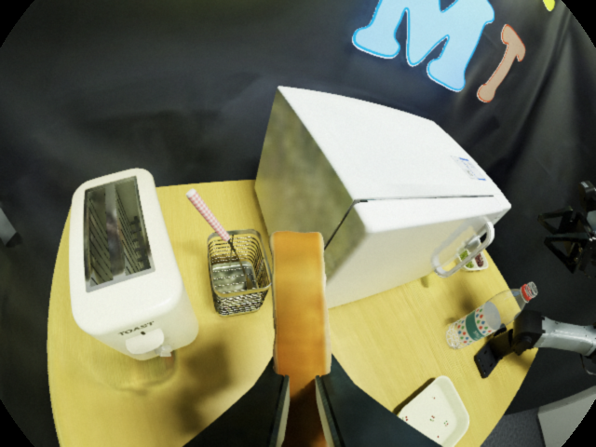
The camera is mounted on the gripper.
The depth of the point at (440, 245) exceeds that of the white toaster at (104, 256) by 61 mm.
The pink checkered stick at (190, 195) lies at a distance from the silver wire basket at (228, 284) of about 168 mm.
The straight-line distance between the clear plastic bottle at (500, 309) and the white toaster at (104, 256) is 624 mm.
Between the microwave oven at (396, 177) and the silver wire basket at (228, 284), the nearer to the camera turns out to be the microwave oven.
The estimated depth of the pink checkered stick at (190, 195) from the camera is 267 mm.
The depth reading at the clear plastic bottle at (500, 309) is 289 mm.
